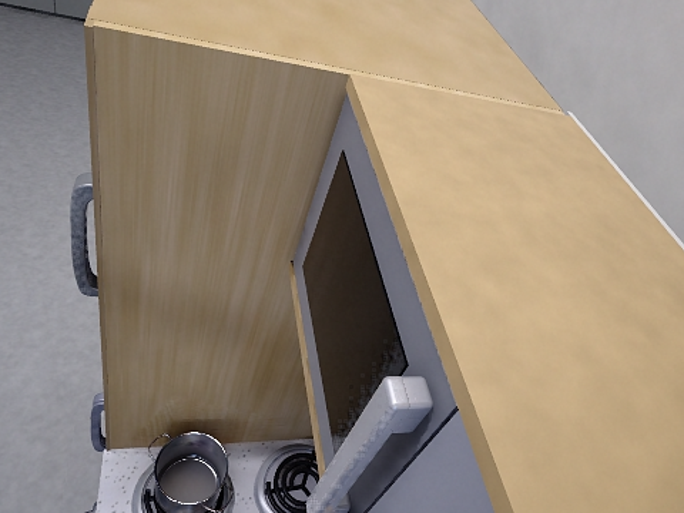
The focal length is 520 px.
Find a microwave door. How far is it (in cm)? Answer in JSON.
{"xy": [351, 332], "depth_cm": 35.1}
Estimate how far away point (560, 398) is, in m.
0.23
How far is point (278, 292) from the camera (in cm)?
56.4
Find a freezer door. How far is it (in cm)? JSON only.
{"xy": [86, 190], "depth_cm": 48.5}
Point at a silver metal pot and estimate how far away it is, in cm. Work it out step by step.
Pixel: (185, 459)
Endpoints: (155, 478), (227, 467)
Apparent size = √((227 - 155)² + (478 - 467)²) = 73 px
True size ≈ 10.3 cm
Distance = focal length × true size / apparent size = 520 × 10.3 / 73 = 73.4 cm
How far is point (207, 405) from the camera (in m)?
0.71
